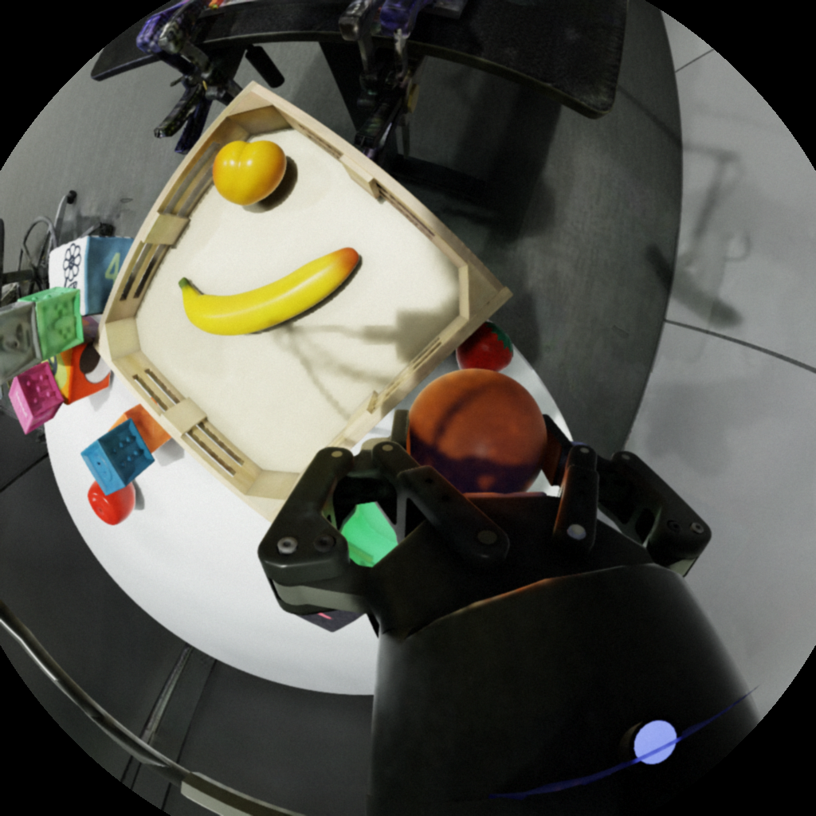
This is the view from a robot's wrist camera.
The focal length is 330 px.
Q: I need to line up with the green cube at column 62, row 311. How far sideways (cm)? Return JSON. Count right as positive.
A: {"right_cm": -34.9}
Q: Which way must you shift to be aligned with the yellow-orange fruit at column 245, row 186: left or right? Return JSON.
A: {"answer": "left"}
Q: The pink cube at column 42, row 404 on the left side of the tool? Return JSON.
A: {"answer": true}
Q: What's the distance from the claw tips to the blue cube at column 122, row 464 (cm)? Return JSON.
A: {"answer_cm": 32.1}
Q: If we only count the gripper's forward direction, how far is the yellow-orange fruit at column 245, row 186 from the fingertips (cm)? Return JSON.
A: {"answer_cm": 7.4}
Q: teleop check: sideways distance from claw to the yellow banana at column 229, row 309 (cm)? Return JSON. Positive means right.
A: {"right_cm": -18.2}
